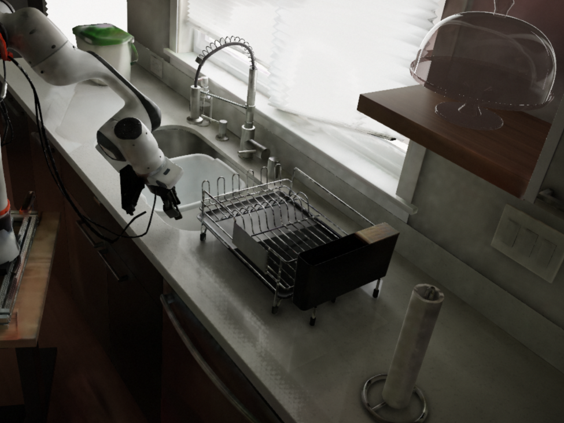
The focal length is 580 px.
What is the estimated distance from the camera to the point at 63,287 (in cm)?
273.7

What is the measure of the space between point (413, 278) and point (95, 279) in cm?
117.3

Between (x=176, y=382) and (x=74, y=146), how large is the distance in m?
0.905

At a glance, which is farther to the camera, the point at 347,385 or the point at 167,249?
the point at 167,249

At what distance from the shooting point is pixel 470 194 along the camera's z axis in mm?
1443

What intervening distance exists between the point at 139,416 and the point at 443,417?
4.479 ft

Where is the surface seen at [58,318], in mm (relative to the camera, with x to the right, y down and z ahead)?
(-993, 476, 2564)

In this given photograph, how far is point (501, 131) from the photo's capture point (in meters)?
1.159

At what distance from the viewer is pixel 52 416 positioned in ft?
7.006

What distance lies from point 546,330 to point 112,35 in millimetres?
2011

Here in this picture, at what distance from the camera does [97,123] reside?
2.193 metres

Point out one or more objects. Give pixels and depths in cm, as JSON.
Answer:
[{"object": "black utensil holder", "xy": [372, 249], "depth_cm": 138.0}, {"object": "glass cake stand", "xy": [467, 116], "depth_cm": 117.7}, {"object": "faucet", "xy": [245, 140], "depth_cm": 205.1}, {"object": "glass cake cover", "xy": [524, 66], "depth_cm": 102.9}]

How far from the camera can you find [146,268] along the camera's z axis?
166.8 centimetres

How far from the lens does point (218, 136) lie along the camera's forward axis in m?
2.200

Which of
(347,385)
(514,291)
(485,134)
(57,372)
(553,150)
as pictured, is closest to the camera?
(553,150)

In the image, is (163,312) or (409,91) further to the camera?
(163,312)

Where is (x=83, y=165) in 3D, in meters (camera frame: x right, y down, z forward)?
(-0.658, -0.151, 1.906)

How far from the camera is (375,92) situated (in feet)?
4.158
